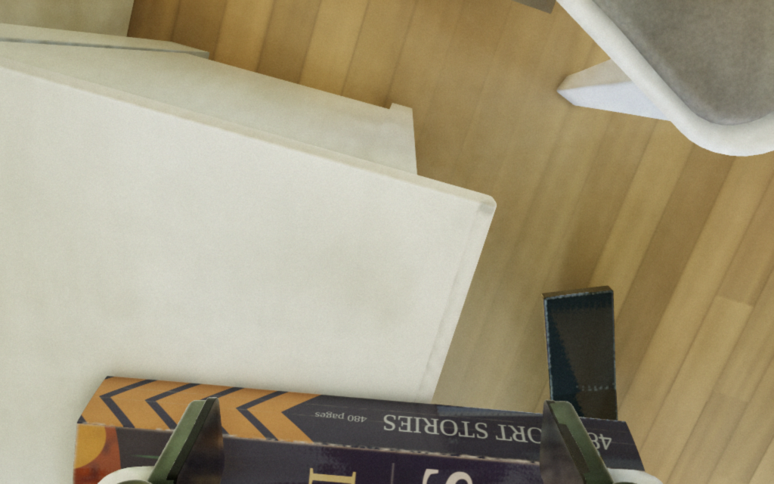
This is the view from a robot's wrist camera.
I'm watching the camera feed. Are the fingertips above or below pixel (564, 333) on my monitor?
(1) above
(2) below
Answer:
2
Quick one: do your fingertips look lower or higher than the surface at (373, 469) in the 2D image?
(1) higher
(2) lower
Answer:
1
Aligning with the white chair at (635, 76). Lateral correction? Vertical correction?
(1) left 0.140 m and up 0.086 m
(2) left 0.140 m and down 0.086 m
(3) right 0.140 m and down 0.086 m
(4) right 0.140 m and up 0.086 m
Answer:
4
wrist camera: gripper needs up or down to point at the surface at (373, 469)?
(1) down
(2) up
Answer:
1
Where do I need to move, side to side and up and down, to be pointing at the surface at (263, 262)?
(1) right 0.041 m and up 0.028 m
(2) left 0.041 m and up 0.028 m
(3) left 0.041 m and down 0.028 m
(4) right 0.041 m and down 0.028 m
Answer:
2
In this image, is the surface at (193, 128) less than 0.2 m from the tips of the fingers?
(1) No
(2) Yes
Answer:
2
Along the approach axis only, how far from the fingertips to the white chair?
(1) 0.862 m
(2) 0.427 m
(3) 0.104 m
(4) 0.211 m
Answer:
4
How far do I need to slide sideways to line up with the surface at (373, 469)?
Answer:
left 0.003 m
